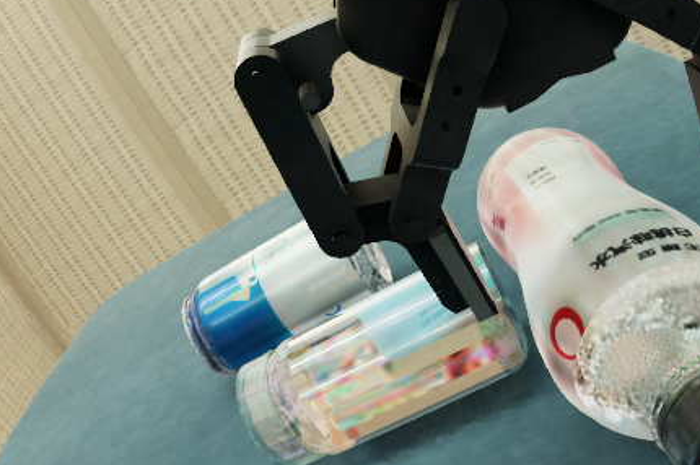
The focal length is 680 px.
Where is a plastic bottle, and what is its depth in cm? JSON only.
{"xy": [551, 194], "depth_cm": 24.4}
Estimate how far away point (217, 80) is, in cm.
109.4
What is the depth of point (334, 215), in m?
0.170
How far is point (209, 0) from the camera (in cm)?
102.6
